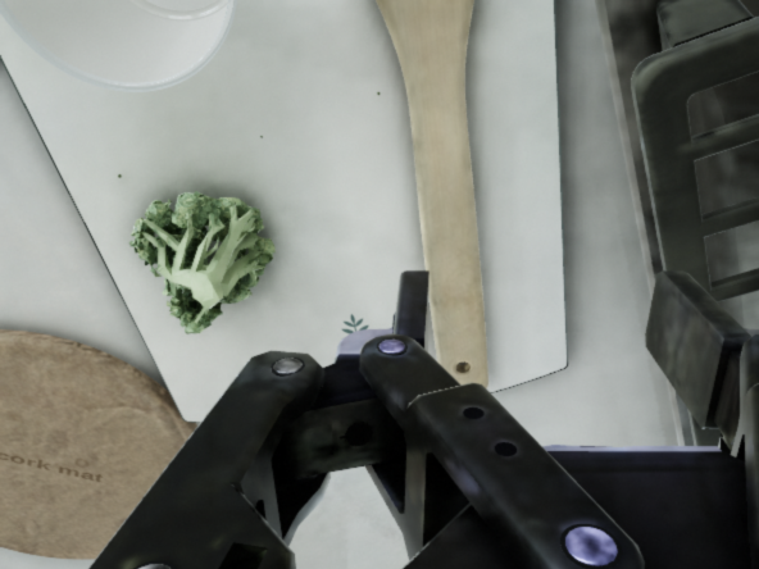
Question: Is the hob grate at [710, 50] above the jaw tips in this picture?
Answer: yes

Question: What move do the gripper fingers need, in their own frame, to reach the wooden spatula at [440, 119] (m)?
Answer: 0.020 m left, 0.023 m up, 0.120 m forward

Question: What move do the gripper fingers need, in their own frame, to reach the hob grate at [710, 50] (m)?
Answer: 0.070 m right, 0.052 m up, 0.087 m forward

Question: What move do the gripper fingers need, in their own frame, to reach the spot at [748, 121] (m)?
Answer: 0.091 m right, 0.027 m up, 0.094 m forward

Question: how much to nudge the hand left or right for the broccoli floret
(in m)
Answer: 0.119 m left

